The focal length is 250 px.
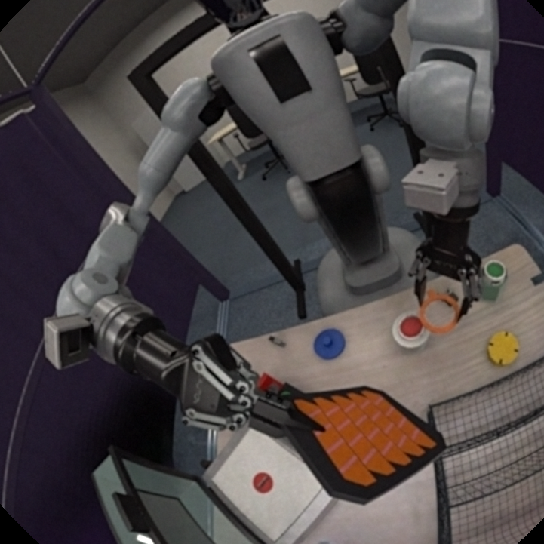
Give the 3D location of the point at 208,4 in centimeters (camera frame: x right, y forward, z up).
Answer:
(-12.5, 26.8, 50.3)

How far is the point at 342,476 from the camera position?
0.12m

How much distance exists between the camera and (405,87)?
0.17 meters

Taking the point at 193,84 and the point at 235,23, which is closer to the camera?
the point at 235,23

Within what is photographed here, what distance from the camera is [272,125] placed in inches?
18.04

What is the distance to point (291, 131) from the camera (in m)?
0.46

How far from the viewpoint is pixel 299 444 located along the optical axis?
0.15 meters

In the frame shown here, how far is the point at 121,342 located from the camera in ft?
0.64

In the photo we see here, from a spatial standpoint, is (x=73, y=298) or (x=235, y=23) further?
(x=235, y=23)

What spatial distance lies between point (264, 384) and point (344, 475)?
0.35m

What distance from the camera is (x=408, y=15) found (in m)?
0.13

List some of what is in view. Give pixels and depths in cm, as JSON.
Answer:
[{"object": "wire mesh basket", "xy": [438, 501], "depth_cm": 19.0}, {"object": "salmon", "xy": [352, 454], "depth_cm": 14.4}, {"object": "blue lid", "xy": [323, 345], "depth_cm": 51.0}, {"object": "sealer", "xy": [167, 515], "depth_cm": 24.3}, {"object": "yellow lid", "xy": [497, 354], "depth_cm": 29.0}, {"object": "ring", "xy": [429, 327], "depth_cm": 32.6}]

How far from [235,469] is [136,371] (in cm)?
29.3

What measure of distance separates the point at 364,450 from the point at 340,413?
49mm

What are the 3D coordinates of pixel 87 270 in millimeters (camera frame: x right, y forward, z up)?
(-226, 250, 1)

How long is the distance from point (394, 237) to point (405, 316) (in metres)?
0.80

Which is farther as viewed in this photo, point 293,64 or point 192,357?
point 293,64

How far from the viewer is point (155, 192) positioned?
0.54 meters
